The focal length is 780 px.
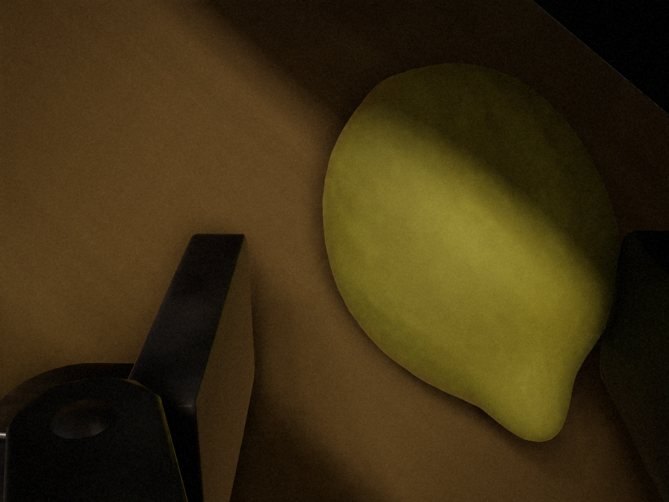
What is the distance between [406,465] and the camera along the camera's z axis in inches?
4.66

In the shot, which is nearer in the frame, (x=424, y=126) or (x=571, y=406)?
(x=424, y=126)

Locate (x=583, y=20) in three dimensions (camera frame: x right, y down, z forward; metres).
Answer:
(0.051, -0.047, 0.159)

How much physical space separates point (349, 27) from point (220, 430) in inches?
3.75

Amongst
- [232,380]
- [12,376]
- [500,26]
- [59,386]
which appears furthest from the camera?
[500,26]

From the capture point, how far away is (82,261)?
0.389 ft

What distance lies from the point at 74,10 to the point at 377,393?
84mm

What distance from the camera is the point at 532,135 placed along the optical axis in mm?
98

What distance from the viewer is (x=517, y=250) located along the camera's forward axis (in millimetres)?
91

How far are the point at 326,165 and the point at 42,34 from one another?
0.05m

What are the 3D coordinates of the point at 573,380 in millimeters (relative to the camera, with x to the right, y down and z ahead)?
(30, 16, 99)

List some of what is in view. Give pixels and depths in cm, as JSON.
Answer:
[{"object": "lemon", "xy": [504, 280], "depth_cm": 9.1}]

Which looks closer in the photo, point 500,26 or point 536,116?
point 536,116

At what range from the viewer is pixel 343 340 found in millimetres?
124

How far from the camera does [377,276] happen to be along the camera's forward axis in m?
0.10

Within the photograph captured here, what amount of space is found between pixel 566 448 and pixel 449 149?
0.06 metres

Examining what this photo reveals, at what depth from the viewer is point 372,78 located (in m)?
0.15

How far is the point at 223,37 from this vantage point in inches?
5.56
